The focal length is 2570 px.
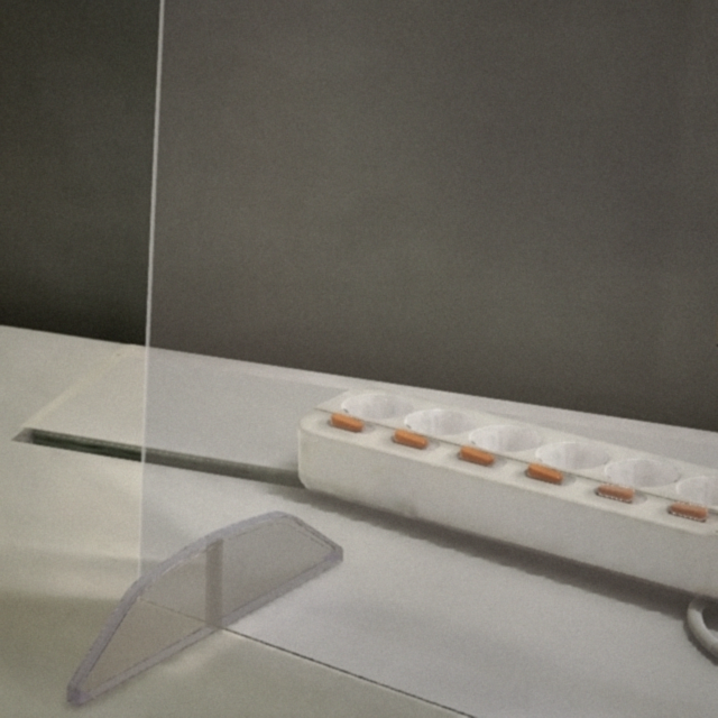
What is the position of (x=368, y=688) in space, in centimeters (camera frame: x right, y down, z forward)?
(0.4, 15.5, 120.7)

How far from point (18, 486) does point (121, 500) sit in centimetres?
6.0

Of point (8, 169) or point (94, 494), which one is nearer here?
point (94, 494)

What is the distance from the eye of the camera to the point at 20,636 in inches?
49.10

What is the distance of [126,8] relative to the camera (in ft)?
5.142

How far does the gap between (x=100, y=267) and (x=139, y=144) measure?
90mm

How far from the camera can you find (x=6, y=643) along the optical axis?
124.0cm

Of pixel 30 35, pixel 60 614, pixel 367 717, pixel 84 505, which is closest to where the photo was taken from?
pixel 367 717

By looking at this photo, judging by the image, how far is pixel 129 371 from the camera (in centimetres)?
158.1

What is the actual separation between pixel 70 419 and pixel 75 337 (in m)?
0.151

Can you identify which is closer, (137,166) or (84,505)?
(84,505)

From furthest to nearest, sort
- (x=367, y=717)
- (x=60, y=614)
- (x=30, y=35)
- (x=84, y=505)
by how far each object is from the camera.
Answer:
(x=30, y=35), (x=84, y=505), (x=60, y=614), (x=367, y=717)

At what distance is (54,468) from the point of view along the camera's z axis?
1.440 meters

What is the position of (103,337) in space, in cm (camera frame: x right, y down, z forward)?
(-16.4, -1.4, 165.5)

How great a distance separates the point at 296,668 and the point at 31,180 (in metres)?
0.515

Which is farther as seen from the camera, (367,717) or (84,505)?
(84,505)

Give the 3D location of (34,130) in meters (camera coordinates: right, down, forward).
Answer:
(-0.204, -0.144, 1.618)

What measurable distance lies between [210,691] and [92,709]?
57 millimetres

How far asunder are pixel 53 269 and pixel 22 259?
0.85 inches

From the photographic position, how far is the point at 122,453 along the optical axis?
4.846 ft

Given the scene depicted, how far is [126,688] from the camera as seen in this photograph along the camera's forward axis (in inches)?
47.28

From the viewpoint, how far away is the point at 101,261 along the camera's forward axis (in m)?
1.636

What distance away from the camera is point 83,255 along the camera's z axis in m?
1.638
